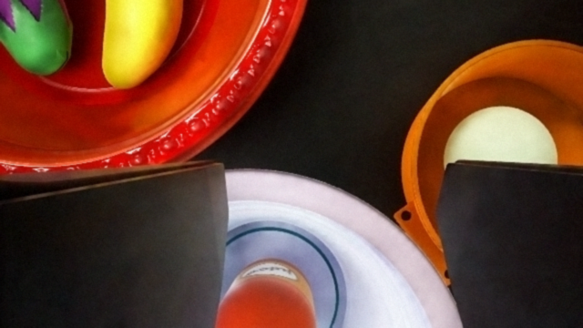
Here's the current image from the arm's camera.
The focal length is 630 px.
Query: Follow the gripper's pointing line: does it get within 2 inches of the point at <55, 122>? Return a boolean.
Result: false
Query: Which is closest to the pincers, the point at <63, 17> or the point at <36, 153>?
Result: the point at <36, 153>
Query: How far is the point at <55, 122> from where the picture was taken?
Result: roughly 9.3 inches
